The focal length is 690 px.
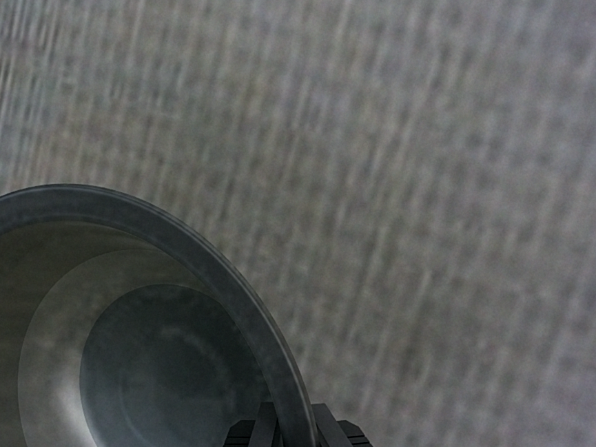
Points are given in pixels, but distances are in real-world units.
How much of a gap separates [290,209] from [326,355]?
0.175 ft

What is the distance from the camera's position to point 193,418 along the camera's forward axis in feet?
0.71

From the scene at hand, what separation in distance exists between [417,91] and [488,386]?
9.9cm

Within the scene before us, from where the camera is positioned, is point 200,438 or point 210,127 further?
point 210,127

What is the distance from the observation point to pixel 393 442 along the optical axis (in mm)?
238

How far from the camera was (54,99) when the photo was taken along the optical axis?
27.7 centimetres

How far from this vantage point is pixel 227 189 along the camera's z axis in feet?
0.83

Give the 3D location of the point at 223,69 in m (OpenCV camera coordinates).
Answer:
(-0.027, -0.055, 0.249)

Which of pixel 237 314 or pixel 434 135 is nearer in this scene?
pixel 237 314

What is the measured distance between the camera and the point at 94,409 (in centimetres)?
23.3

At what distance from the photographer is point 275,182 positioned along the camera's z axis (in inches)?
9.67

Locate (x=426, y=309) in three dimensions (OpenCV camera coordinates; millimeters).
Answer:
(43, 29, 230)

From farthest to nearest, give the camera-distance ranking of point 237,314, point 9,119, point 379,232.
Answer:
1. point 9,119
2. point 379,232
3. point 237,314

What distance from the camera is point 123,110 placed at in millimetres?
266

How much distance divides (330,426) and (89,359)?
104 millimetres

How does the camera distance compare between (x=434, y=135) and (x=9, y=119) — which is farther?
(x=9, y=119)

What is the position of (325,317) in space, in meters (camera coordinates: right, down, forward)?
(0.010, 0.033, 0.243)

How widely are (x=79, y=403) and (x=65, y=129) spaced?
10.8 centimetres

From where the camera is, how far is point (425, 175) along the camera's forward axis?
0.23m

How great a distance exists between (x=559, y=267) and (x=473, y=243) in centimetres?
2.7

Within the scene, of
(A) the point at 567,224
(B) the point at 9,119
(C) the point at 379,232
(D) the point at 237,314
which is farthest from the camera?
(B) the point at 9,119

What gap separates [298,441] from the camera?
15.3cm
